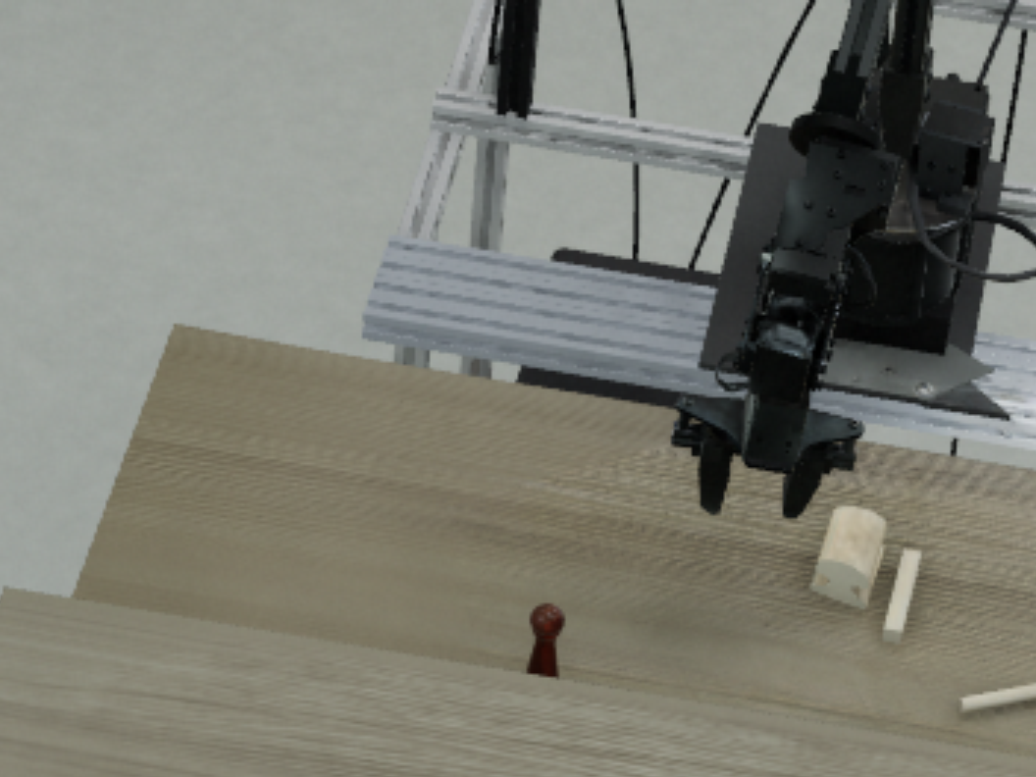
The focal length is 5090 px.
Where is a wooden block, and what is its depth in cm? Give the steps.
Pixel: (837, 581)
Endpoints: (837, 599), (865, 509)
Apparent size = sqrt((865 - 837)**2 + (599 - 509)**2) = 94 px
Physical size ~ 5.5 cm
Depth = focal length * physical size / apparent size = 5090 * 5.5 / 94 = 297.8 cm
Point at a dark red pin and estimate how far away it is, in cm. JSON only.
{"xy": [545, 646], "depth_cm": 271.9}
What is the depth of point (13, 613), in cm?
257.5
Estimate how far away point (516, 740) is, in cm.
254.2
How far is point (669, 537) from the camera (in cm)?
287.2
